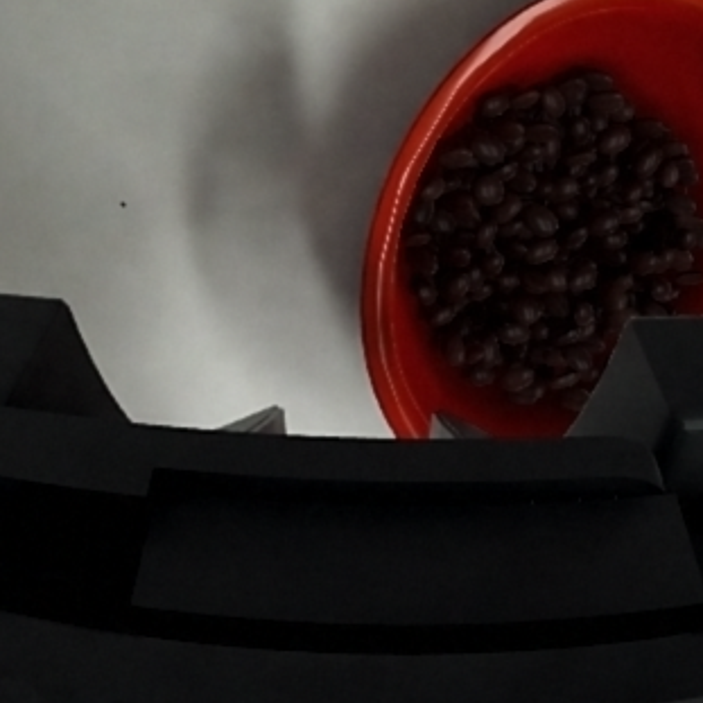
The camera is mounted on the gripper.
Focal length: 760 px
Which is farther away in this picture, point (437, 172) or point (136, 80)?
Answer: point (437, 172)
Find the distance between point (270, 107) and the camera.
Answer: 8.2 inches
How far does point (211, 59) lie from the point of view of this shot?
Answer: 7.7 inches
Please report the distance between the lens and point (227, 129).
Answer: 8.1 inches
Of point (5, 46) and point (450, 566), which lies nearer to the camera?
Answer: point (450, 566)
